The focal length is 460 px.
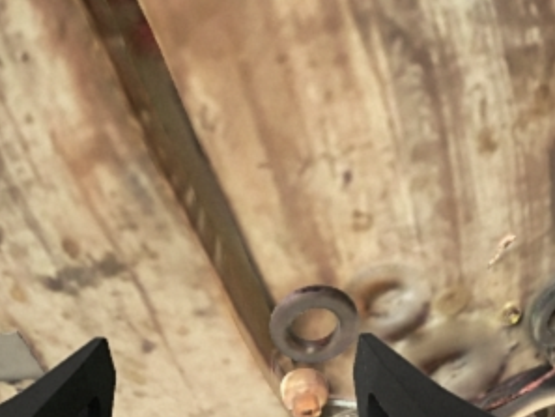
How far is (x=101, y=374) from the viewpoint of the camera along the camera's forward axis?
0.10 m

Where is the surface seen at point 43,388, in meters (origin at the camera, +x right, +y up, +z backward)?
(-0.042, -0.033, -0.072)

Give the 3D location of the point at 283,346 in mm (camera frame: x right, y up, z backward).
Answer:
(2, -46, -149)

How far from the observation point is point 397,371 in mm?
83

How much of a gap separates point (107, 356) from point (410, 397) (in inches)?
2.76

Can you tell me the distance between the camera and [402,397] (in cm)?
7.6

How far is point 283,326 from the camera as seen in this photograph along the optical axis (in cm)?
14.5

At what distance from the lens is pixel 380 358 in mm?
90

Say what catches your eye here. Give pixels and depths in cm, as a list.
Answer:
- small washer (331, 296): 14.1 cm

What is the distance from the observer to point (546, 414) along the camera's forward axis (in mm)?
177

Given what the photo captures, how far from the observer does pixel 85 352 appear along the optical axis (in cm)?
9.0

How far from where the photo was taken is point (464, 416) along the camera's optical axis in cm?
6.4
